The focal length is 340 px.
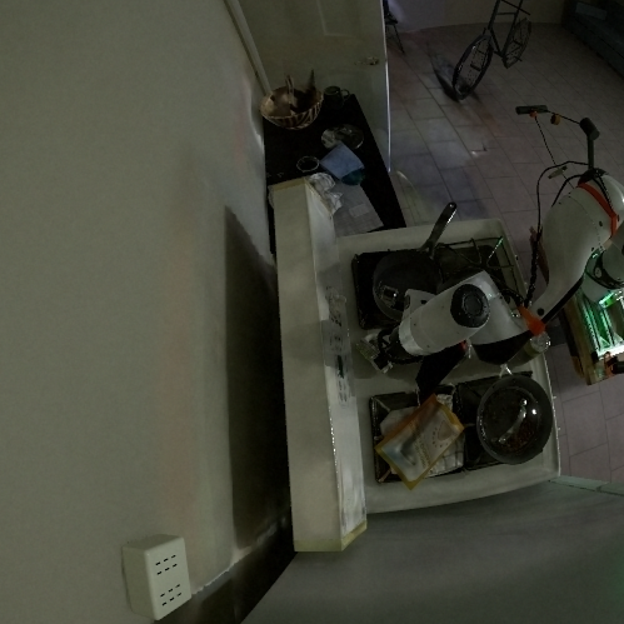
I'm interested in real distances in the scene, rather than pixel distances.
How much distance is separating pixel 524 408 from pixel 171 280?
77.9 centimetres

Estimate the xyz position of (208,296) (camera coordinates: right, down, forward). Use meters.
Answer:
(-0.203, -0.031, 0.637)

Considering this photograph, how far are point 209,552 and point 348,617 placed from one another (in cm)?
26.7

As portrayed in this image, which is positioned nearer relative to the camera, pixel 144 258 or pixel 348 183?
pixel 144 258

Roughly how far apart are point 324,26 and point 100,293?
5.681ft

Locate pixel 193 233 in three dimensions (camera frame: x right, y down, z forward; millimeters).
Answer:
(-228, -156, 611)

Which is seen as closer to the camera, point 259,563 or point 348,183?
point 259,563

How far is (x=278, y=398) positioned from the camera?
100.9 centimetres

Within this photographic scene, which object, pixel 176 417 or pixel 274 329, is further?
pixel 274 329

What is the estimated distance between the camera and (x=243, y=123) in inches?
45.68

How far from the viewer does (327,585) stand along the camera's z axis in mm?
365

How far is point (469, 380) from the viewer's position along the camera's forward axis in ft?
2.516

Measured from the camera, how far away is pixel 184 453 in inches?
17.44

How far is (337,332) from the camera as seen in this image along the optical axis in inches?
26.16

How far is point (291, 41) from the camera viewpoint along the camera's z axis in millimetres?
1411

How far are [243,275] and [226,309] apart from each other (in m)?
0.179

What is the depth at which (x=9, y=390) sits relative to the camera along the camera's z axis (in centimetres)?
19.0
